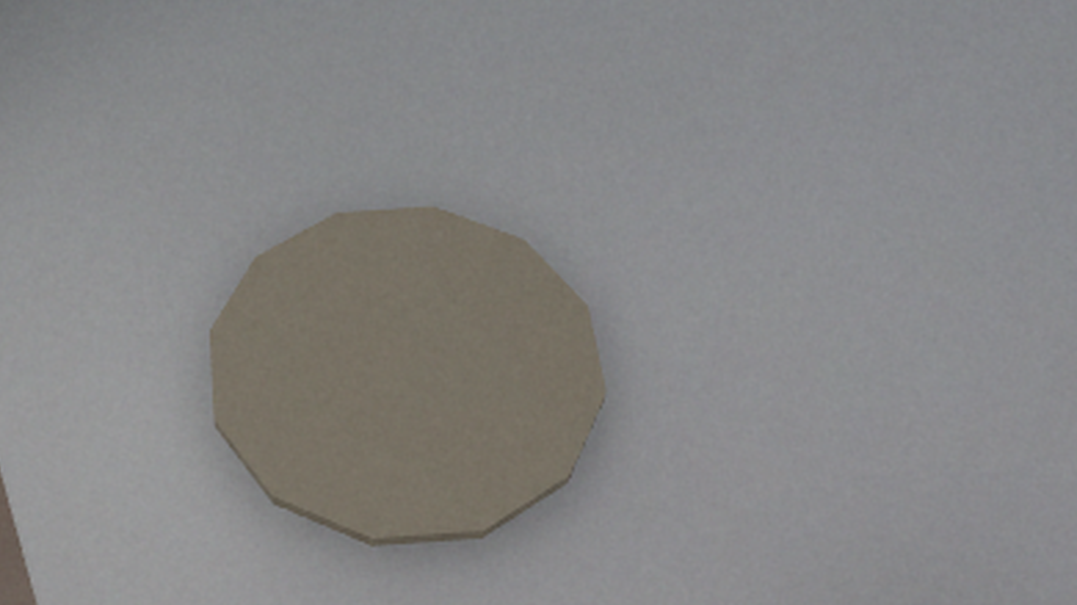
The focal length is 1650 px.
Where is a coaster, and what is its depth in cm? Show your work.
Position in the image: (379, 407)
Edges: (212, 388), (598, 364)
Size in pixels = sqrt((598 - 212)**2 + (388 - 364)**2) = 387 px
Real size ~ 7.3 cm
Distance from the camera = focal length * real size / size in pixels = 1650 * 7.3 / 387 = 31.1 cm
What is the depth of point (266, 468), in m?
0.300
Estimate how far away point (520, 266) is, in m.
0.325
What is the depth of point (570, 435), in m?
0.303
